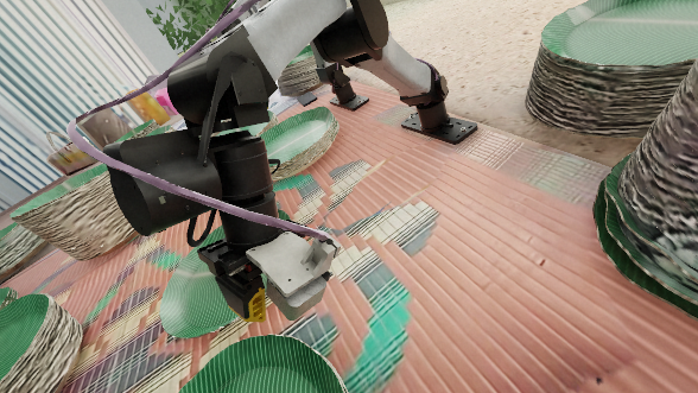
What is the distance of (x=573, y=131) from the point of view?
506 millimetres

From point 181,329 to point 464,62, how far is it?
1.029 m

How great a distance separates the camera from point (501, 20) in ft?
3.603

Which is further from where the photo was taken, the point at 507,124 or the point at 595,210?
the point at 507,124

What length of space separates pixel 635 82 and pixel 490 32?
74.9cm

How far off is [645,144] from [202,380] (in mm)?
654

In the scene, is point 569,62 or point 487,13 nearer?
point 569,62

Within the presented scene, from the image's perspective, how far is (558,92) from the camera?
51.5cm

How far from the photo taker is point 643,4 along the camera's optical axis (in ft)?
1.853

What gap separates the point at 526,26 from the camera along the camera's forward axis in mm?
973

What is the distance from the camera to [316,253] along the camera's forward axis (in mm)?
275

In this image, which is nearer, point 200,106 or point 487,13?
point 200,106

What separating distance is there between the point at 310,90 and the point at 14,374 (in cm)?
125.4

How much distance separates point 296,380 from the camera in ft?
1.316

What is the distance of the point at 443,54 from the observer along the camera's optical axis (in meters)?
1.091

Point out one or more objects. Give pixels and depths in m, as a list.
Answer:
- green plate (283, 147): 0.942 m

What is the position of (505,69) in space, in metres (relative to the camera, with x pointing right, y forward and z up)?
(0.413, 0.826, 0.337)

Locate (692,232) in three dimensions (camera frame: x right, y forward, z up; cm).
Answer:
(31.2, 28.2, -3.3)
